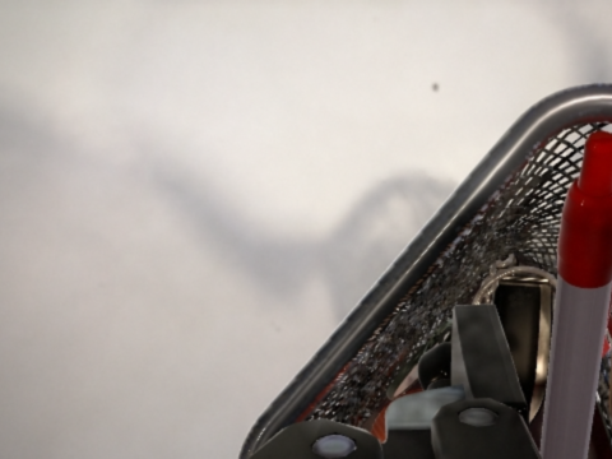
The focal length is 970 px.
fingertips to the pen at x=579, y=338:
14mm
the gray pen holder at x=450, y=263 alignment move from the tool axis:
left: 17mm and up: 14mm
TCP lateral offset to pixel x=68, y=241:
left: 114mm
